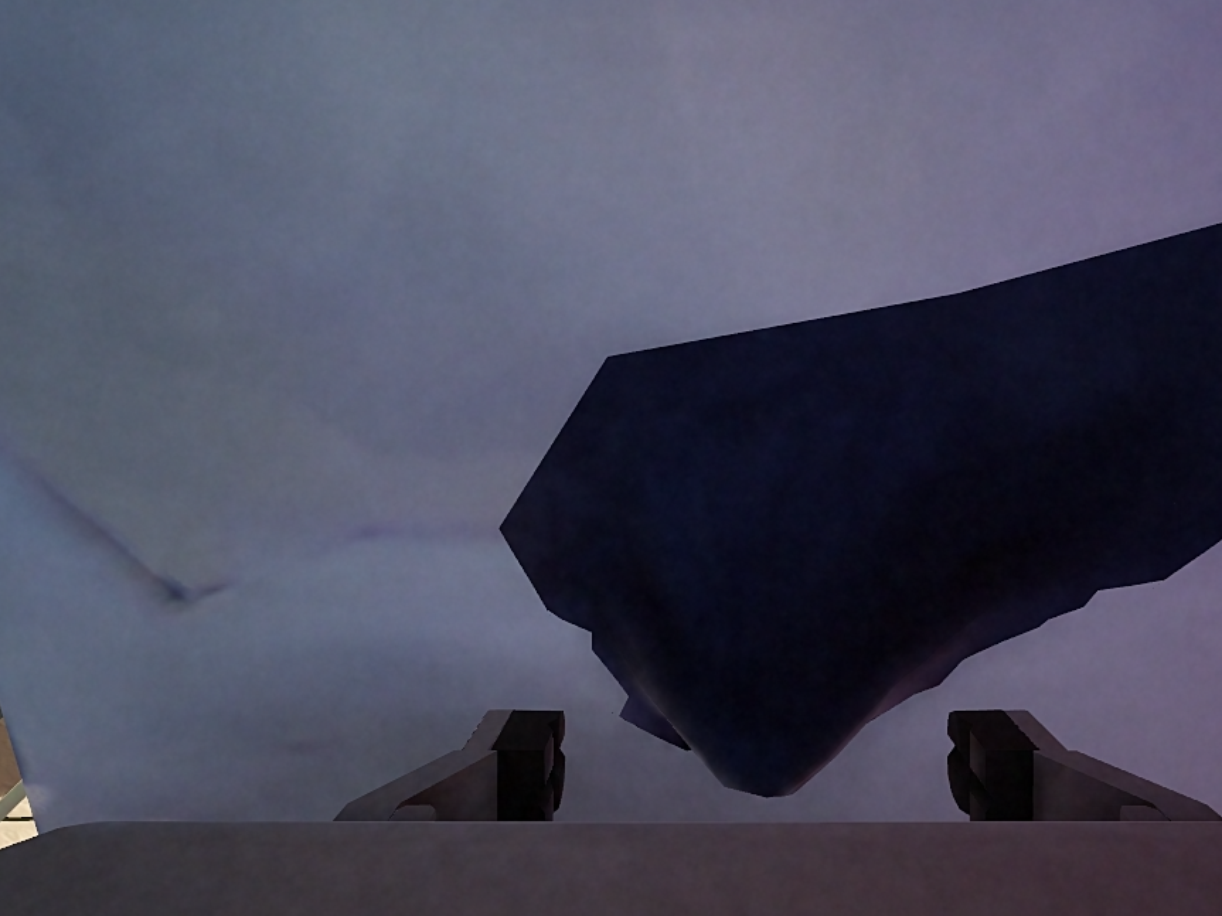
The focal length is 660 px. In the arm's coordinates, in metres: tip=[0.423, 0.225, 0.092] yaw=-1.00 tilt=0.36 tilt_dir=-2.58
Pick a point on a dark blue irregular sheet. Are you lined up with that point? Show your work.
Dark blue irregular sheet: at (813, 531)
Going straight down, the gripper lands at: (750, 680)
Gap right in the picture ≈ 0.014 m
Gap up in the picture ≈ 0.030 m
Picture right, in the arm's axes = (cos(yaw), sin(yaw)) = (cos(-1.00), sin(-1.00)) = (0.540, -0.841)
Picture up, in the arm's axes = (-sin(yaw), cos(yaw)) = (0.841, 0.540)
Move = gap right · picture right + gap up · picture up = 0.014 · (0.540, -0.841) + 0.030 · (0.841, 0.540) = (0.033, 0.004) m
Goal = tip + move = (0.423, 0.225) + (0.033, 0.004) = (0.456, 0.229) m
Distance to move = √(0.033² + 0.004²) = 0.033 m
Lined up (within 0.02 m)? 0.033 ≥ 0.02, so no
